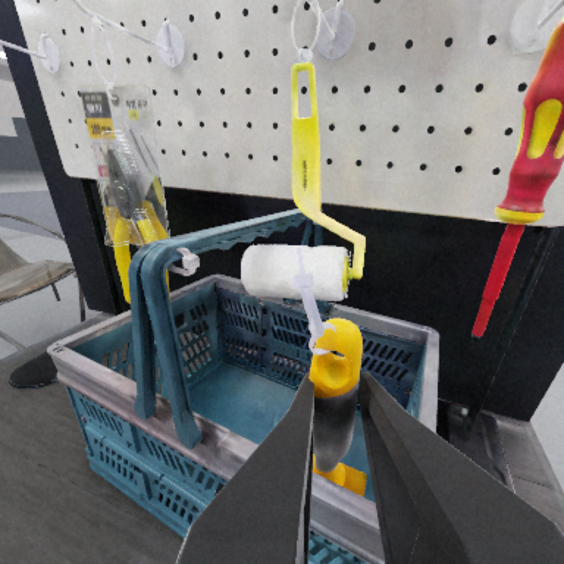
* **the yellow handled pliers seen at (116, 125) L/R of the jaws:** left
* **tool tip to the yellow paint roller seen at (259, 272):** 10.6 cm
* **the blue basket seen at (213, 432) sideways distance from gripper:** left by 7.3 cm
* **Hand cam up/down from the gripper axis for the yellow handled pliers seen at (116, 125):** up
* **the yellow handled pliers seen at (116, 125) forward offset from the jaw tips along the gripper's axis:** 17.2 cm
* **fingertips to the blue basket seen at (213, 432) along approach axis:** 2.3 cm
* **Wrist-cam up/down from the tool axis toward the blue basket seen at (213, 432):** down
